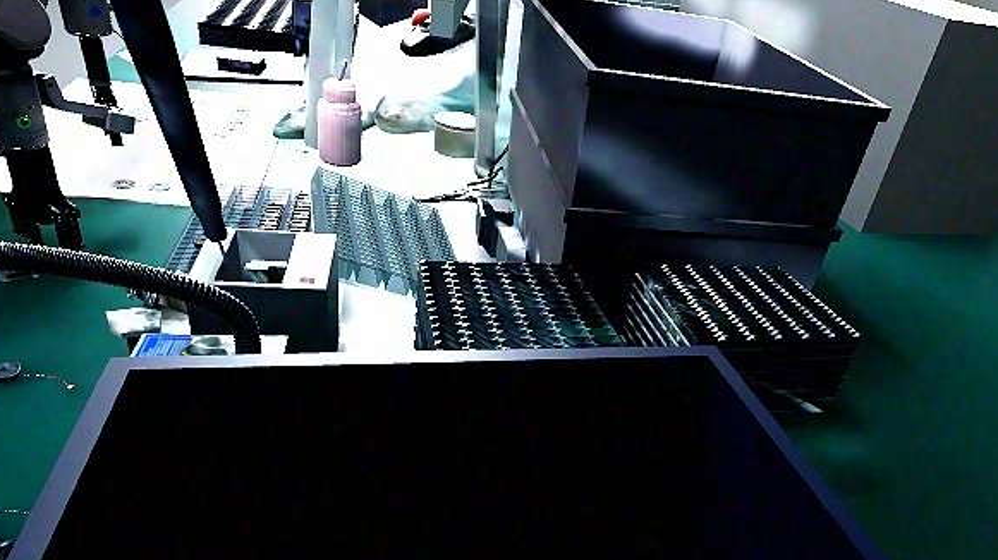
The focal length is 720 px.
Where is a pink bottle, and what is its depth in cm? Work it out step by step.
Location: (340, 105)
Endpoints: (340, 87), (340, 166)
Span in the image = 166 - 87 = 79 px
Actual span ≈ 13.8 cm
Depth = focal length * actual span / span in the image = 720 * 13.8 / 79 = 125.8 cm
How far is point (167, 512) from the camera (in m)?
0.453
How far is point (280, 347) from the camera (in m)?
0.709
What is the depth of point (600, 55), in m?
1.332
